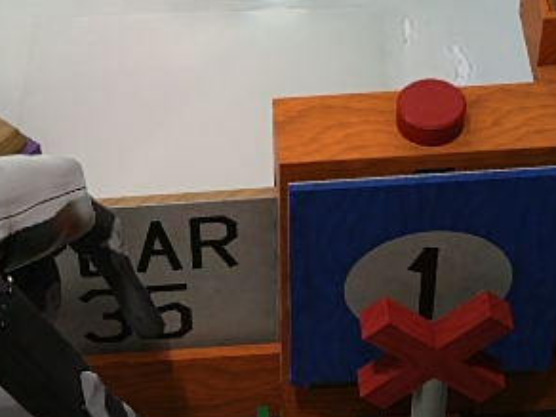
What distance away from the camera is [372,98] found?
710 millimetres

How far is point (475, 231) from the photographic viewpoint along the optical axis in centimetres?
71.8

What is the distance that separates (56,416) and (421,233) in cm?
16.6

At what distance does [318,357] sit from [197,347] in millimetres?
51

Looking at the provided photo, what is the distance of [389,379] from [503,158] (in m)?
0.096

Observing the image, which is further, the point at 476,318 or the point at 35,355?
the point at 476,318

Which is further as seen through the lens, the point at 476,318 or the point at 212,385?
the point at 212,385

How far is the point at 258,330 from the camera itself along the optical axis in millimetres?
783

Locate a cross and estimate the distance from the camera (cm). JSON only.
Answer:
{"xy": [400, 368], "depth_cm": 73.4}

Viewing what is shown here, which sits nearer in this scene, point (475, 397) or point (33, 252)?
point (33, 252)

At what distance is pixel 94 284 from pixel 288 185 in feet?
0.329

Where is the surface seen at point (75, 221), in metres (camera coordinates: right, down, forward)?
(-0.064, 0.004, 0.636)

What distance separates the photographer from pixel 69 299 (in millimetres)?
759

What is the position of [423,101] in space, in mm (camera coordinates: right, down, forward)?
(50, -37, 695)

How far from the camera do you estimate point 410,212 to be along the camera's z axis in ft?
2.318

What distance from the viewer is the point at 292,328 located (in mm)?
754

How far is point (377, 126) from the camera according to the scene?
0.701 m

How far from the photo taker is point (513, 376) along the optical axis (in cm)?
78.7
